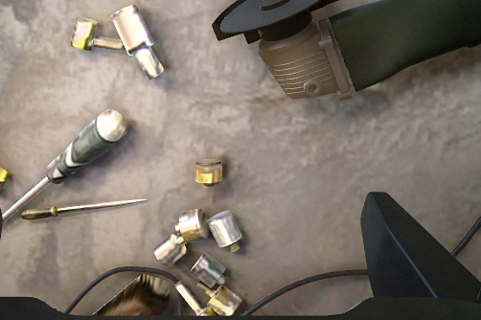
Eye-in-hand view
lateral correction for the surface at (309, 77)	Right
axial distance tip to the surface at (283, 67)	356 millimetres
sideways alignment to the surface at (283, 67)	Right by 92 millimetres
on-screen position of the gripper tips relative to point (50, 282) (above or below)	Above
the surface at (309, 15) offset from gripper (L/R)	Right by 111 millimetres
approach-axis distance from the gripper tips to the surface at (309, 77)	349 millimetres
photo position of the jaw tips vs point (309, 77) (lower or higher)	Lower
